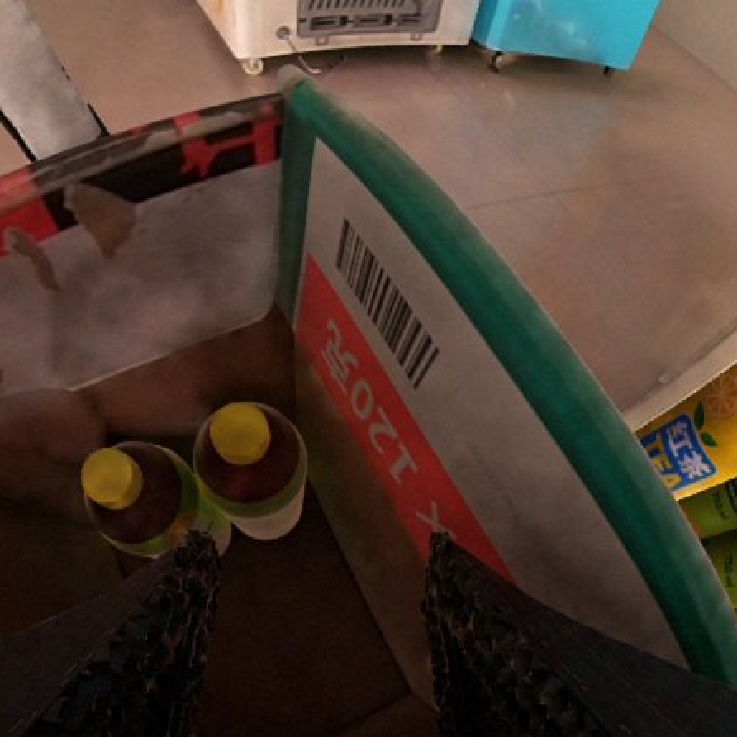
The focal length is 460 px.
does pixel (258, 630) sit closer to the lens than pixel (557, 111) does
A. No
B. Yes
B. Yes
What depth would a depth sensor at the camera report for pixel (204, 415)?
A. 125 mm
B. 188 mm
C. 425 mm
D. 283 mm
D. 283 mm
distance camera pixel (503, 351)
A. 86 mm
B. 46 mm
A. 86 mm
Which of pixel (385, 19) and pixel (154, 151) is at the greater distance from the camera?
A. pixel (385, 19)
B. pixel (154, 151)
A. pixel (385, 19)
